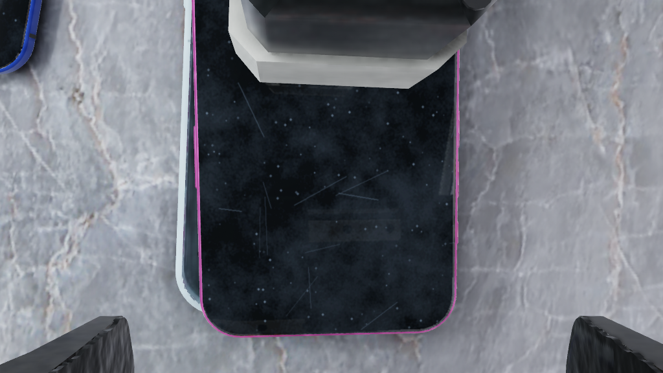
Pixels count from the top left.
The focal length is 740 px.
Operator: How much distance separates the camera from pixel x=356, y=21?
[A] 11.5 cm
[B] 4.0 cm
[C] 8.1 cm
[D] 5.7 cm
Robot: [C] 8.1 cm
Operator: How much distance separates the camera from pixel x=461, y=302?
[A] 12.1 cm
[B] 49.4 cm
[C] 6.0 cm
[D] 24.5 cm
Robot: [D] 24.5 cm
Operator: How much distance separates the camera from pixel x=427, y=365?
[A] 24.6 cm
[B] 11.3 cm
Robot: [A] 24.6 cm
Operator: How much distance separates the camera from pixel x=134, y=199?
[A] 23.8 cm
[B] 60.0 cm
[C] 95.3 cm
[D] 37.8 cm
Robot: [A] 23.8 cm
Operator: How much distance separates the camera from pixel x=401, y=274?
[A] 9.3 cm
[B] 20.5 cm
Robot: [B] 20.5 cm
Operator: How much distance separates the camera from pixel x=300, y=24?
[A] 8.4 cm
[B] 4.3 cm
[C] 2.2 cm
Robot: [A] 8.4 cm
